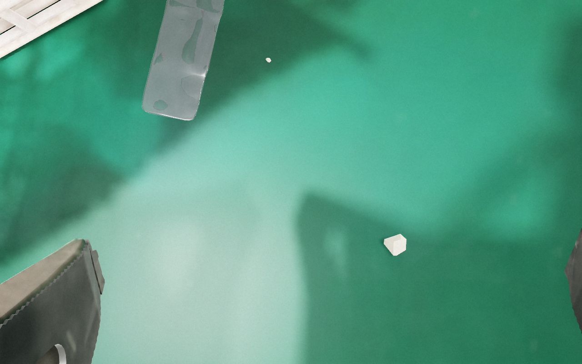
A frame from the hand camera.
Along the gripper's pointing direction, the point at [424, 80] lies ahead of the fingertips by 0.098 m.
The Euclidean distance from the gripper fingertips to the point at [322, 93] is 0.100 m.
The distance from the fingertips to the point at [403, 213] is 0.088 m.
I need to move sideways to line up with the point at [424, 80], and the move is 0.038 m to the right.
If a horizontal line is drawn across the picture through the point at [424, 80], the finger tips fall below it.
